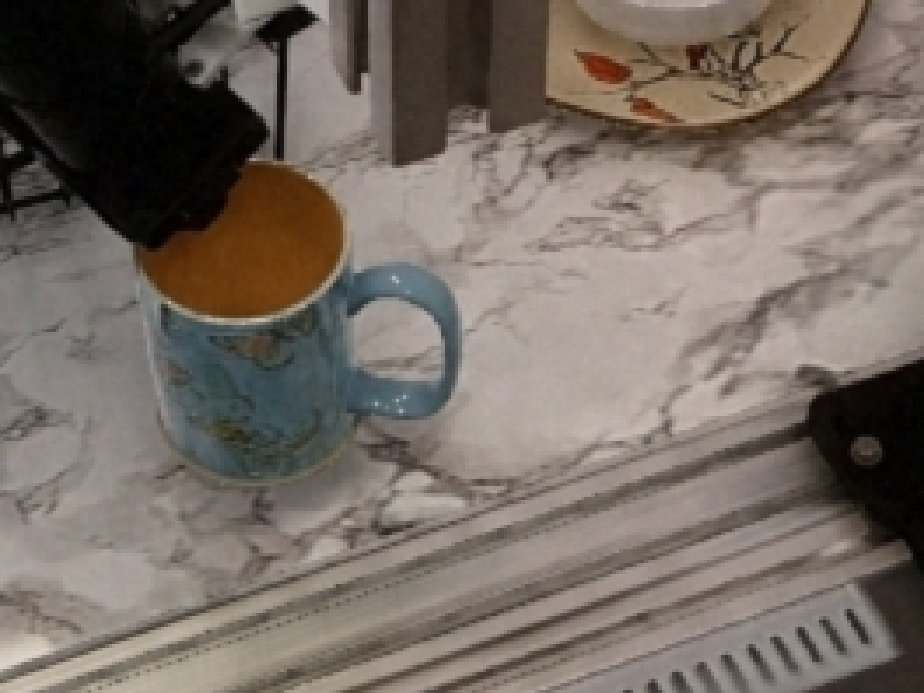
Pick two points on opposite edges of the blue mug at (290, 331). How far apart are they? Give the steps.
True size ≈ 11.1 cm
Edge pixels: (227, 204), (347, 444)
Size in the image = √((347 - 227)² + (444 - 204)²) = 268 px
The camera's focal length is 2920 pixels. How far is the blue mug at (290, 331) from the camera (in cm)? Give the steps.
Distance from the camera = focal length × true size / size in the image = 2920 × 11.1 / 268 = 120.9 cm
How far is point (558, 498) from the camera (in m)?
1.24
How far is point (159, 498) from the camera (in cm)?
125.8
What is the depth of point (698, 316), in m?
1.29
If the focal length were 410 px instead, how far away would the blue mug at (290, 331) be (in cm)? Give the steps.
Distance from the camera = focal length × true size / size in the image = 410 × 11.1 / 268 = 17.0 cm
